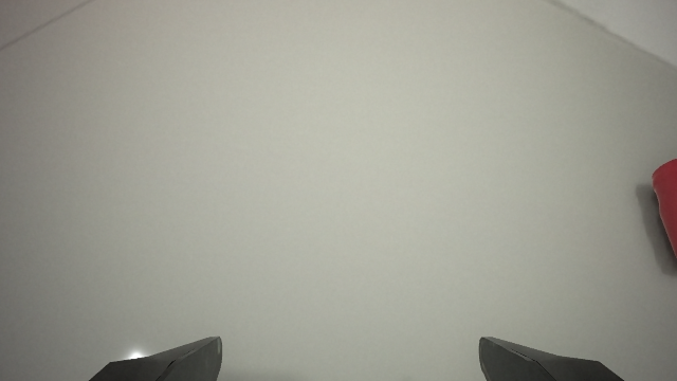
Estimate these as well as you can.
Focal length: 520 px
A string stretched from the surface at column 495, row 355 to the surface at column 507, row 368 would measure 8 mm.
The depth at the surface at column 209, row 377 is 116 mm.
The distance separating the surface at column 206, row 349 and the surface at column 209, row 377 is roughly 7 mm.
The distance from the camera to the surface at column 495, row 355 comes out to 115 mm.
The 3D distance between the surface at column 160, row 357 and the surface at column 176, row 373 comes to 8 mm.
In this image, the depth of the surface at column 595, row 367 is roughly 91 mm.
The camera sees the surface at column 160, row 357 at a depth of 98 mm.
